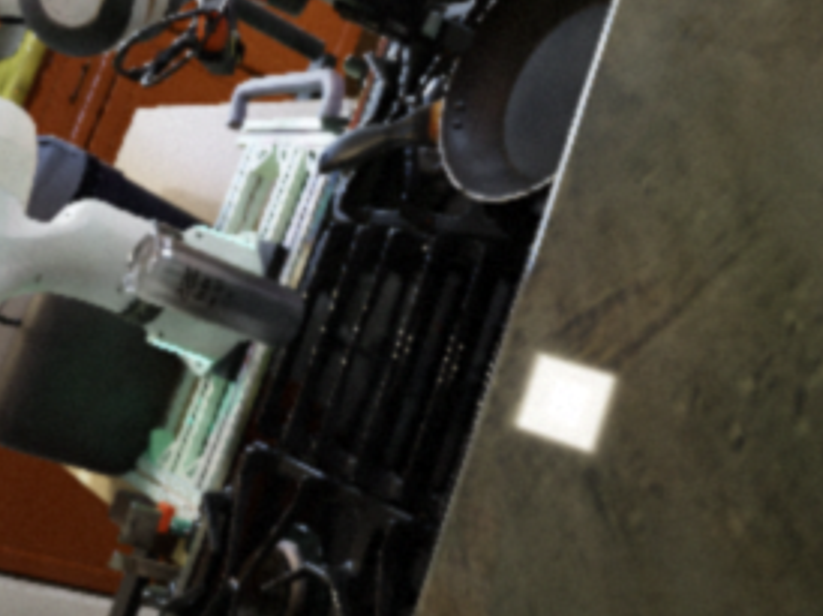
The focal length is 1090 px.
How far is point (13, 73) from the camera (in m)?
2.520
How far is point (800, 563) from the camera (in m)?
0.398
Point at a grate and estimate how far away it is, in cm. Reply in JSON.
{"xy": [431, 286], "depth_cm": 85.7}
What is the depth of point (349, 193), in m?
1.006
